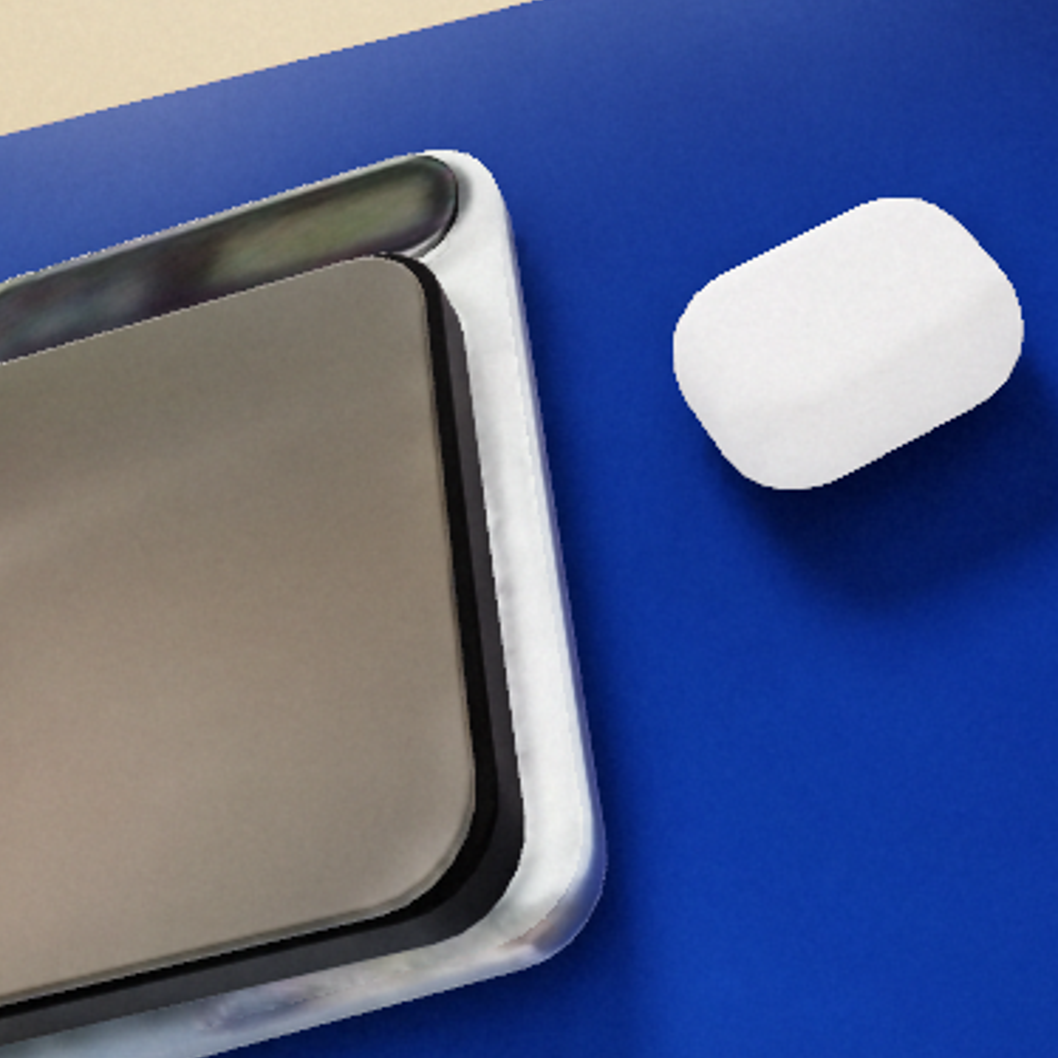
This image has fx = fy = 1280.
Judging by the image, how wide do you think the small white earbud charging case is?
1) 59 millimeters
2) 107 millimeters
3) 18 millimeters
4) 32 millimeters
1
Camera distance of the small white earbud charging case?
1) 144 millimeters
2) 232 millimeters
2
